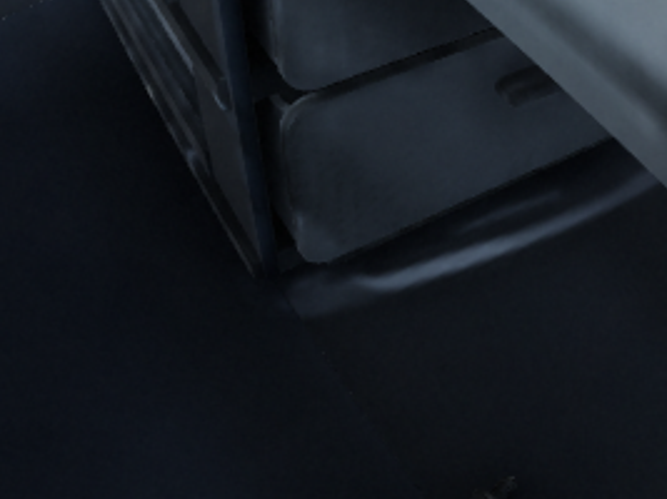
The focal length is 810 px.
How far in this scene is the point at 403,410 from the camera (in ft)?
0.507

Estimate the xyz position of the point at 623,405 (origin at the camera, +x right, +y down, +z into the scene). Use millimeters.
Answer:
(56, 31, 150)

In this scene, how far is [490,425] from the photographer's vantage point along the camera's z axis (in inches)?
5.94

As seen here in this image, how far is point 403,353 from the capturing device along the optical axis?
0.162 m

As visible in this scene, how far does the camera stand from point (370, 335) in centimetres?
16.5

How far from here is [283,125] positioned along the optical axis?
13.9 centimetres

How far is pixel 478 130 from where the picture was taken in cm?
16.2

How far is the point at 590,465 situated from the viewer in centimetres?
14.4

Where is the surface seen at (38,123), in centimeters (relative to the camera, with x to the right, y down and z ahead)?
(-8.0, -3.3, 21.0)

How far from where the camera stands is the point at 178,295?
0.566 ft

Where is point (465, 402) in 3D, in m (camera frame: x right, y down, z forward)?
(0.025, 0.030, 0.154)

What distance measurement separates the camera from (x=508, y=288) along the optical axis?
6.68 inches
